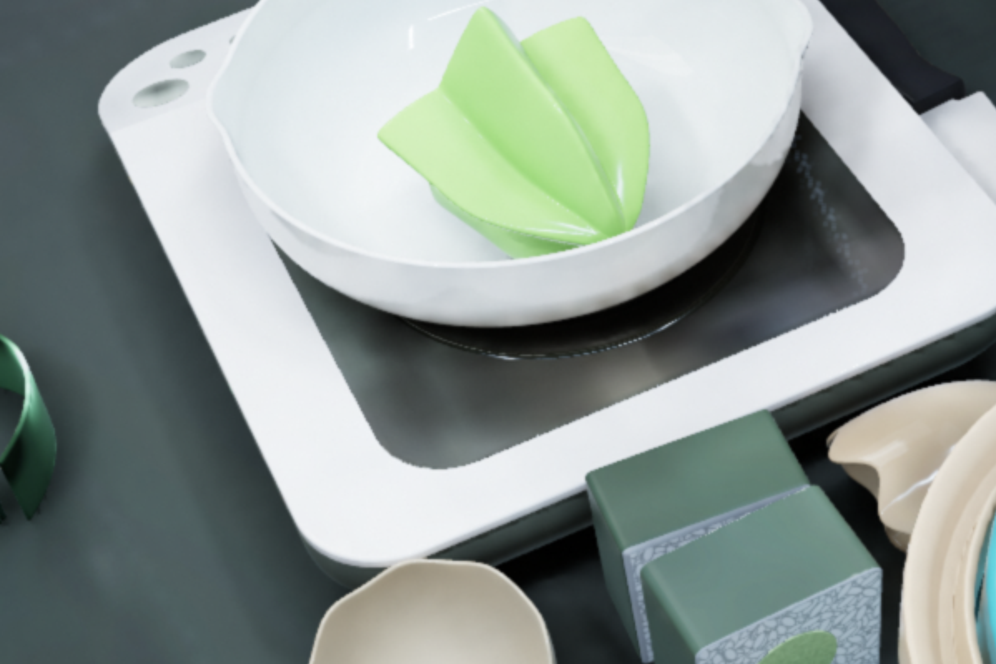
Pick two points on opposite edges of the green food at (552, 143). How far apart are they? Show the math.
Actual span ≈ 4.8 cm
Opposite edges: (449, 60), (640, 214)
Span in pixels = sqrt((640 - 449)^2 + (214 - 60)^2) = 245 px
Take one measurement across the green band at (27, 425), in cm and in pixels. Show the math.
Actual span ≈ 3.2 cm
Opposite edges: (27, 364), (27, 520)
Span in pixels = 520 - 364 = 156 px
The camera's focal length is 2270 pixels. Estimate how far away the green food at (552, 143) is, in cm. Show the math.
Distance from the camera = focal length * actual span / span in pixels = 2270 * 4.8 / 245 = 44.5 cm
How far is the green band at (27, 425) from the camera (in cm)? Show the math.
Distance from the camera = focal length * actual span / span in pixels = 2270 * 3.2 / 156 = 46.6 cm
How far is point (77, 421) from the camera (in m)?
0.489
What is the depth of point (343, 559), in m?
0.415
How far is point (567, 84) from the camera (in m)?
0.446
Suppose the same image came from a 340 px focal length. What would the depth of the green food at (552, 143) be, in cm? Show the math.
Distance from the camera = focal length * actual span / span in pixels = 340 * 4.8 / 245 = 6.7 cm
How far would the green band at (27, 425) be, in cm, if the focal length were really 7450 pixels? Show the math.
Distance from the camera = focal length * actual span / span in pixels = 7450 * 3.2 / 156 = 152.8 cm
